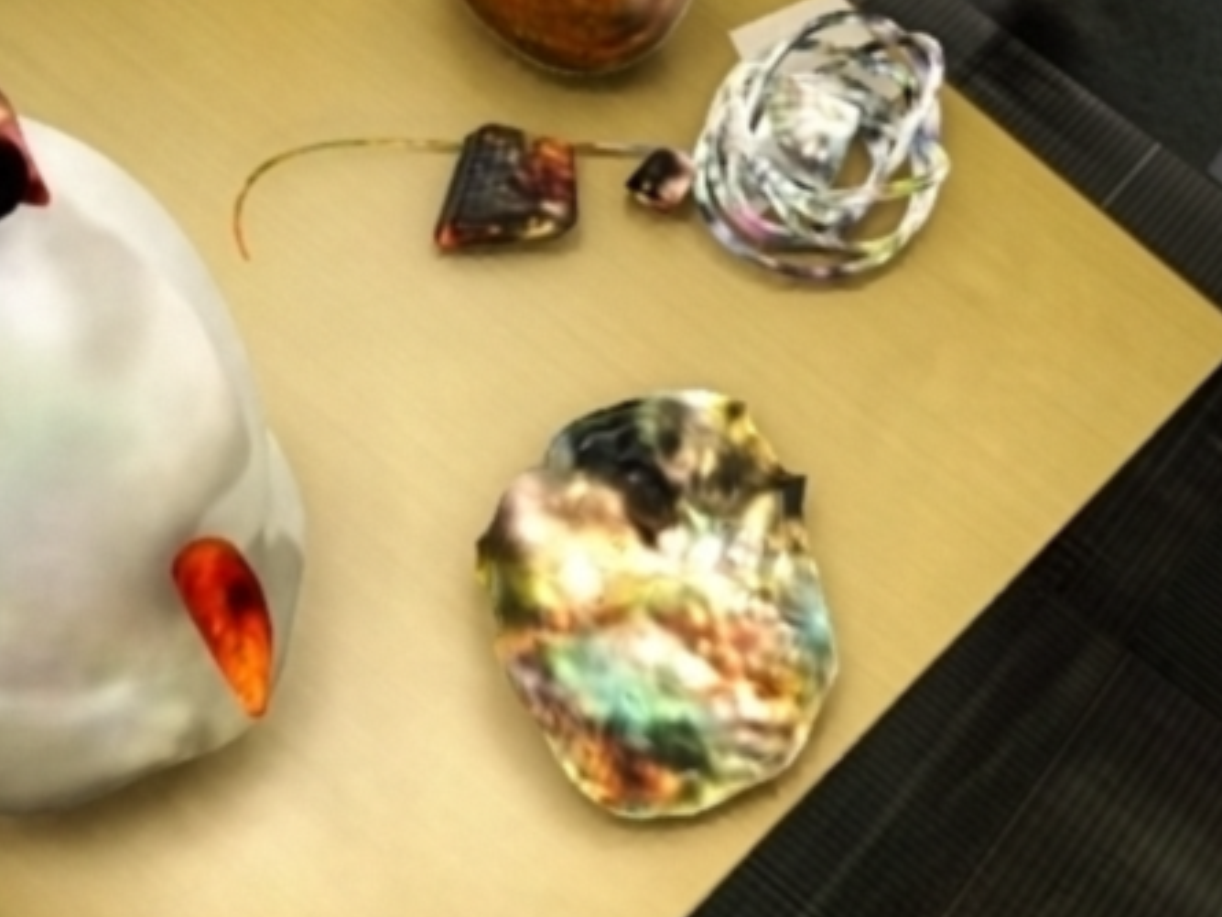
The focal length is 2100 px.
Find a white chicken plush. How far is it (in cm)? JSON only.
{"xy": [100, 594], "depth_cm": 60.4}
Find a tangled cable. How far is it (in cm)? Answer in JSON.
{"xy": [811, 155], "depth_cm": 92.2}
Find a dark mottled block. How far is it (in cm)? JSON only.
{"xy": [512, 204], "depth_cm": 86.6}
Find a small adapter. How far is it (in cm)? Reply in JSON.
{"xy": [665, 182], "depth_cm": 89.3}
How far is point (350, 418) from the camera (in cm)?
80.4
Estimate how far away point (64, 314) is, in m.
0.556
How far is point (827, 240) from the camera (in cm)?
91.6
